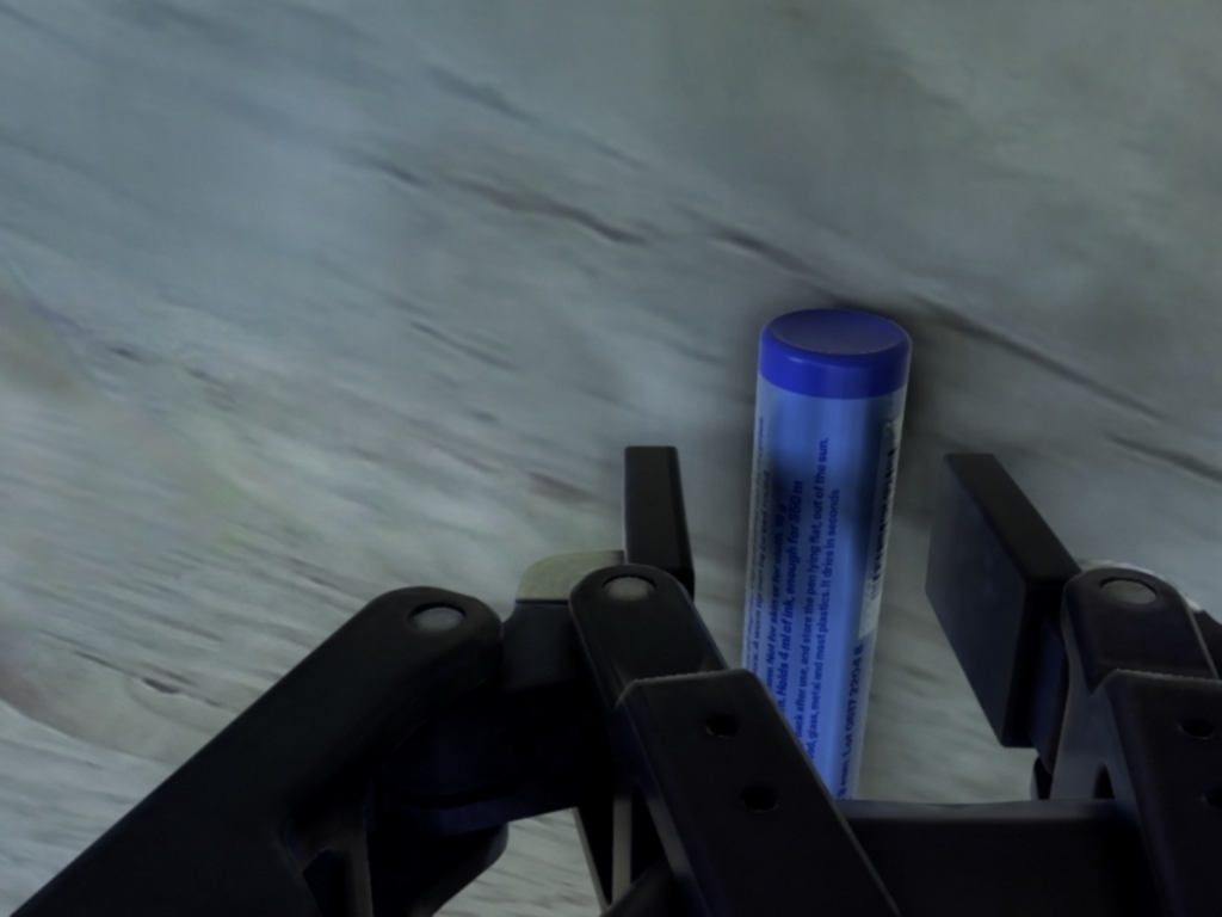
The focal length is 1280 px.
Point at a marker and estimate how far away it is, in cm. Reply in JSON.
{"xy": [822, 684], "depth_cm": 17.3}
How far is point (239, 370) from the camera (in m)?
0.17
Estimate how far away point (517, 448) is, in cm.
17.8
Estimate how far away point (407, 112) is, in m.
0.16
